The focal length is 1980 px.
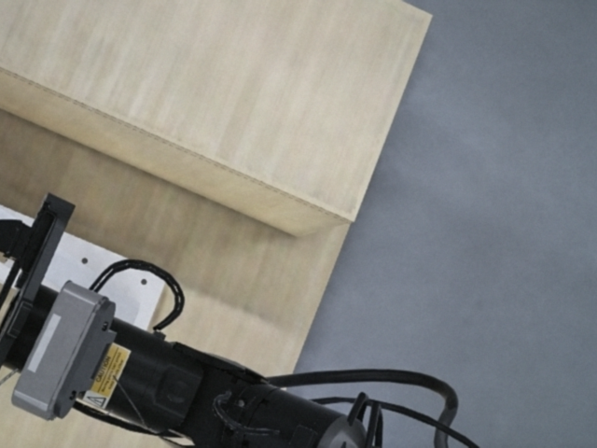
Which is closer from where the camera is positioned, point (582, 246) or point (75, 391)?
point (75, 391)

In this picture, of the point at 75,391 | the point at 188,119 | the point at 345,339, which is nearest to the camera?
the point at 75,391

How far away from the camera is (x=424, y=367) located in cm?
242.7

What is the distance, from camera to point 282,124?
7.032 ft

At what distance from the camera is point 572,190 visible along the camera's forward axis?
98.36 inches

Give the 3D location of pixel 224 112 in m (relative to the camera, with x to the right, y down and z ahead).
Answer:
(-0.079, -0.119, 2.127)

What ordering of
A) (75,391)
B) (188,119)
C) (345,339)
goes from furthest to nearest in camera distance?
(345,339)
(188,119)
(75,391)

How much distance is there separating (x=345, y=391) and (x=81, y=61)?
22.12 inches

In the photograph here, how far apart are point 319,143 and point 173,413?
93.8 centimetres

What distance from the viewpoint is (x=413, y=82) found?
2451 mm

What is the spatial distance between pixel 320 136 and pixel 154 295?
0.295 metres

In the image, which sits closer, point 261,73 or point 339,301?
point 261,73

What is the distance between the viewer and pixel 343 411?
94.25 inches

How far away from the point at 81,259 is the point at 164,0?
33.6 cm

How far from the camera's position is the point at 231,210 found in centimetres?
235.4

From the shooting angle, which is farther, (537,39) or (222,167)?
(537,39)

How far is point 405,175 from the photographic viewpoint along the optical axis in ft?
8.001

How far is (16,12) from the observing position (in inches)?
81.62

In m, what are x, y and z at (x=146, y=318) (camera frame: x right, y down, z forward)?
(-0.175, 0.109, 2.290)

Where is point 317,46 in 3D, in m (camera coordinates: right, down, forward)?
(0.021, -0.193, 2.161)

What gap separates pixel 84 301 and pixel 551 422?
1382 mm

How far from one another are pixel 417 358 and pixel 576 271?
23.8cm

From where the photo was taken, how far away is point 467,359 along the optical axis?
8.014ft
